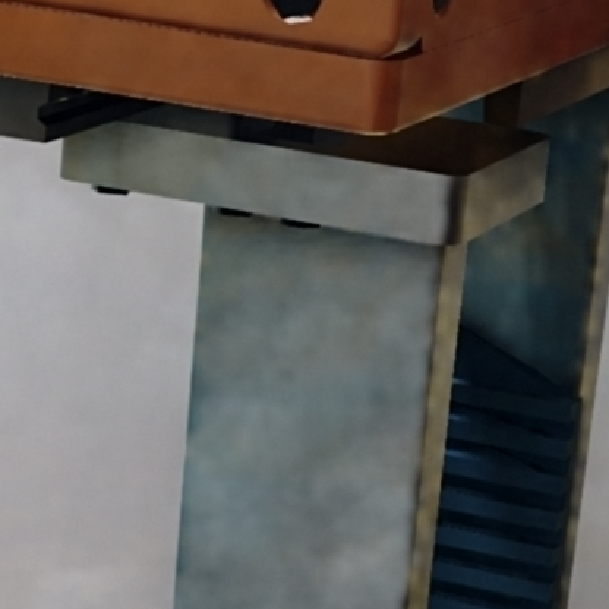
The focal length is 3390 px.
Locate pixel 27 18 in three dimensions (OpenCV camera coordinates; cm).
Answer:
(-2.2, -2.2, 26.4)

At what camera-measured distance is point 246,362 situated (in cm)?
31.6

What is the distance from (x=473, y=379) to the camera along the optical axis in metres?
0.364

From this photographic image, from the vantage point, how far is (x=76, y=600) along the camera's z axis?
45.4 centimetres

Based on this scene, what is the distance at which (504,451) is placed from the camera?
364 millimetres

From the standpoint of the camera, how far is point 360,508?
0.315m

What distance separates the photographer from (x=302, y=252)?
1.023 feet

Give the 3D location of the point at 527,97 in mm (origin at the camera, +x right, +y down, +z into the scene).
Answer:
(20, -18, 304)

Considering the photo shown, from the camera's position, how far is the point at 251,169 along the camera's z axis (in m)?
0.292

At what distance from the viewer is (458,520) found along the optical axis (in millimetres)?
367

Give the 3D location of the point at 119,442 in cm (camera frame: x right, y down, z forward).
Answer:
(-2.5, 1.9, 45.4)

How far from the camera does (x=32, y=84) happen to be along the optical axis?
0.874 feet
